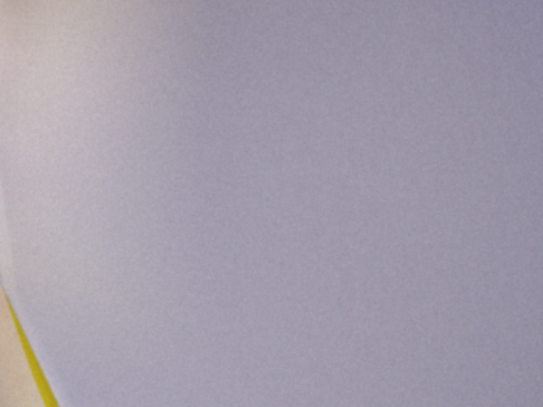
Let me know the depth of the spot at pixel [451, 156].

638 millimeters.

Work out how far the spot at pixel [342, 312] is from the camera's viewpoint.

613 millimeters.

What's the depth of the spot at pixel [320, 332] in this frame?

607 millimeters.

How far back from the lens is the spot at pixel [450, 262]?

635 millimeters.

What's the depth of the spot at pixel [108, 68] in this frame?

578 millimeters.

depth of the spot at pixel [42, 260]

562 millimeters.

